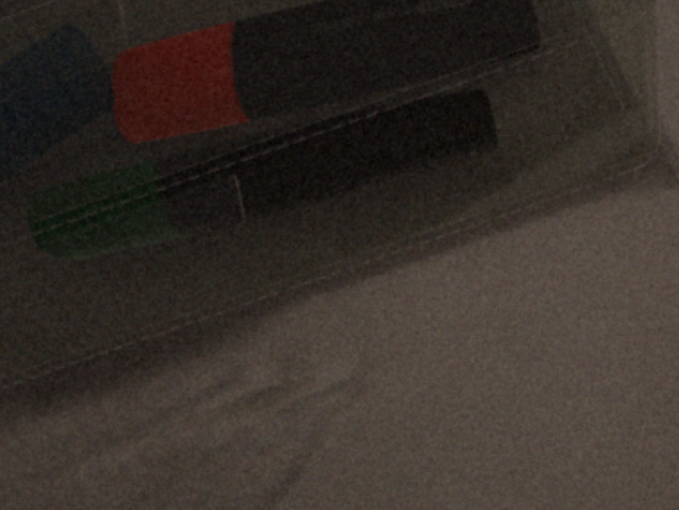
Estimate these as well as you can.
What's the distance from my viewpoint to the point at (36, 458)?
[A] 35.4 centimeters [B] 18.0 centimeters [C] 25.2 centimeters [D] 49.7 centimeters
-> [C]
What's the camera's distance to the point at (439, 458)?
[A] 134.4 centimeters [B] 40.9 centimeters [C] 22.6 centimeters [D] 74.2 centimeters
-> [C]
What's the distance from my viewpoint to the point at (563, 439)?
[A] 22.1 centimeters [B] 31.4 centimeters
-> [A]
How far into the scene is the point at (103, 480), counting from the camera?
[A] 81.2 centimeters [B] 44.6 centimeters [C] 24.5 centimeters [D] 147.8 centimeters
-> [C]
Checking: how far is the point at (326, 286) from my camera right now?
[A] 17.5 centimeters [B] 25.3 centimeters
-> [B]
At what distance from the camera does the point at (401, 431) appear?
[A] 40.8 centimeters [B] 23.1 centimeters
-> [B]
